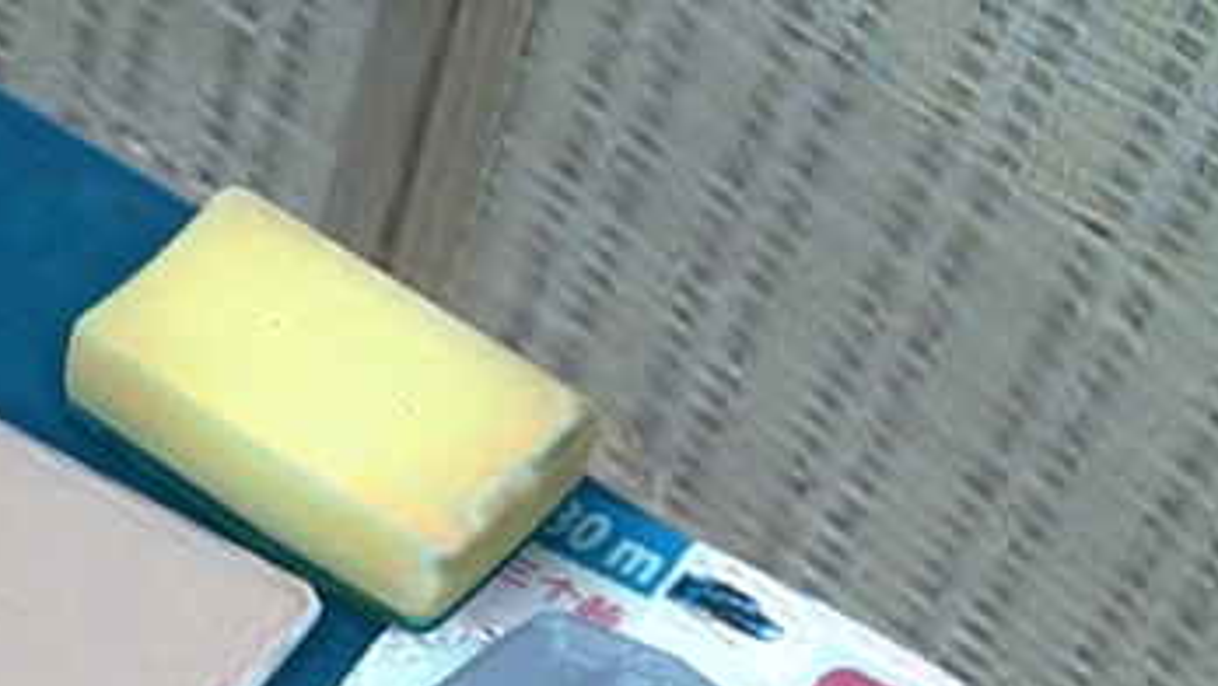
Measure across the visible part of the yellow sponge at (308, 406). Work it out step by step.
True size ≈ 11.7 cm
Opposite edges: (119, 290), (529, 542)
Size in pixels = √((529 − 119)² + (542 − 290)²) = 481 px
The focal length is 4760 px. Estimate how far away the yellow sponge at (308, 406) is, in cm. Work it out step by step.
Depth = focal length × true size ÷ size in pixels = 4760 × 11.7 ÷ 481 = 115.8 cm
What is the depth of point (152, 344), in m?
1.15
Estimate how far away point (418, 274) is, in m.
1.74
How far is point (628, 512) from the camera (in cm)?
118.8
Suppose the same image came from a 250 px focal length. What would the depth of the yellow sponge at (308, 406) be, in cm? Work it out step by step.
Depth = focal length × true size ÷ size in pixels = 250 × 11.7 ÷ 481 = 6.1 cm
